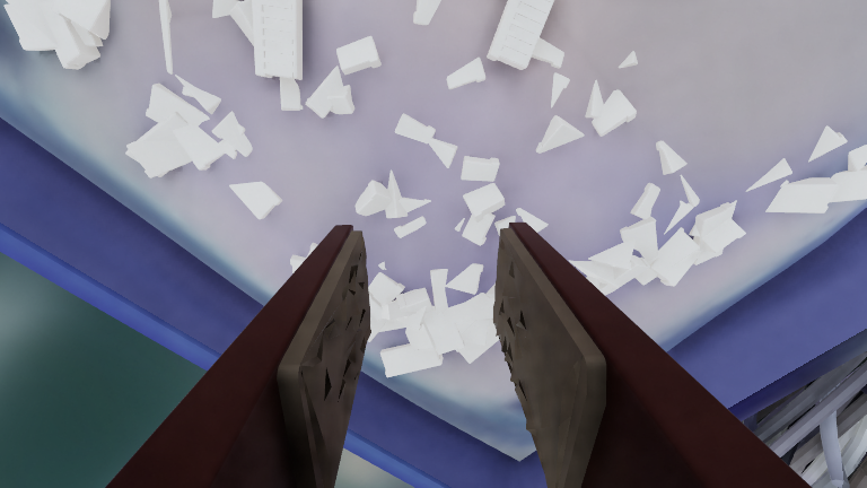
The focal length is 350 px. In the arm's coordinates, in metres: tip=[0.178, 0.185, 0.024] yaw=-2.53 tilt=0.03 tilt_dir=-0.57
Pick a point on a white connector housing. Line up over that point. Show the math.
White connector housing: at (524, 29)
Going straight down, the gripper lands at: (429, 231)
Gap right in the picture ≈ 0.022 m
Gap up in the picture ≈ 0.051 m
Picture right, in the arm's axes = (cos(yaw), sin(yaw)) = (cos(-2.53), sin(-2.53)) = (-0.819, -0.574)
Picture up, in the arm's axes = (-sin(yaw), cos(yaw)) = (0.574, -0.819)
Move = gap right · picture right + gap up · picture up = 0.022 · (-0.819, -0.574) + 0.051 · (0.574, -0.819) = (0.011, -0.054) m
Goal = tip + move = (0.178, 0.185) + (0.011, -0.054) = (0.189, 0.131) m
Length of the move = √(0.011² + (-0.054)²) = 0.055 m
Lined up before the move (within 0.02 m)? 0.055 ≥ 0.02, so no
